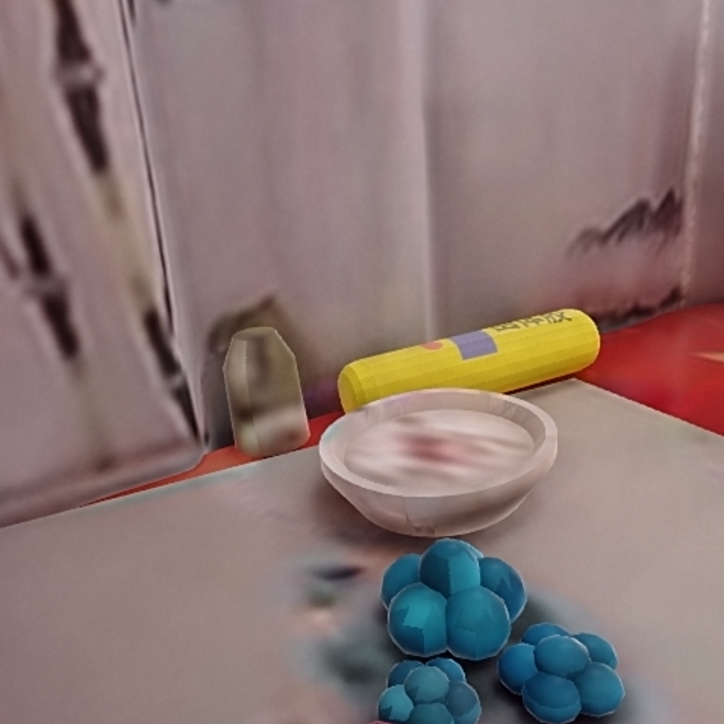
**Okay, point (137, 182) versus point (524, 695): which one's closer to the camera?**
Point (524, 695)

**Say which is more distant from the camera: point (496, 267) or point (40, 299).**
Point (496, 267)

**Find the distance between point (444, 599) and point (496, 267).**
18.0cm

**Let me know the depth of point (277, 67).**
21.8cm

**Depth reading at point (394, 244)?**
23.8cm

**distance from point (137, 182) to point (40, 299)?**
4.1cm

